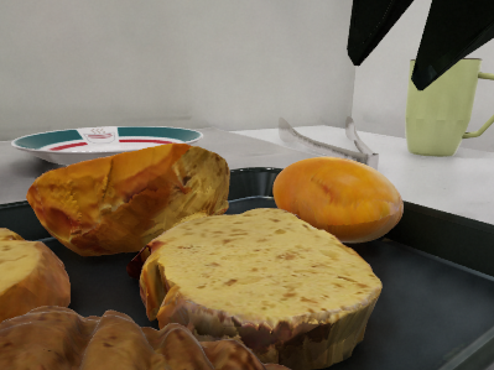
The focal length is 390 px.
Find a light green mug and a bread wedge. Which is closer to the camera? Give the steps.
Light green mug: pixel (442, 121), depth ≈ 48.1 cm
Bread wedge: pixel (72, 198), depth ≈ 19.0 cm
Depths: 19.0 < 48.1
Answer: bread wedge
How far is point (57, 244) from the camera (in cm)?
22.9
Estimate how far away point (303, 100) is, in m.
0.81
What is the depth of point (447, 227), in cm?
21.3
